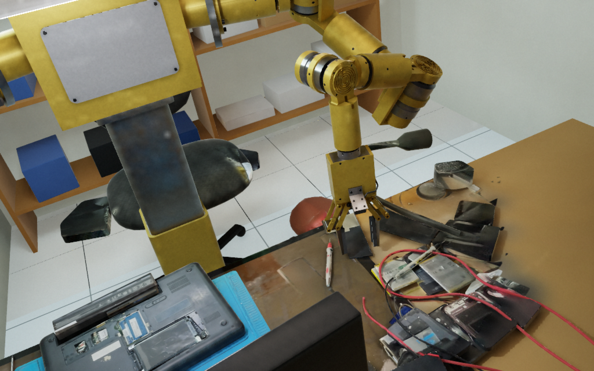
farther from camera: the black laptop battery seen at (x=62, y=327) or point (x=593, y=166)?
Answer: Point (x=593, y=166).
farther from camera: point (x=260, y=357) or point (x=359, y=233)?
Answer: Point (x=359, y=233).
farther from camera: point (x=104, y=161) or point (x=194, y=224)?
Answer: Point (x=104, y=161).
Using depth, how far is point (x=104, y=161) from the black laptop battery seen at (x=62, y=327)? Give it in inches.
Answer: Approximately 66.9 in.
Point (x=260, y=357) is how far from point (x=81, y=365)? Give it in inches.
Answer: Approximately 24.1 in.
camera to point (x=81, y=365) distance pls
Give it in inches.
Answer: Approximately 34.7 in.
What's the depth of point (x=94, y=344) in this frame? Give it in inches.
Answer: Approximately 36.5 in.
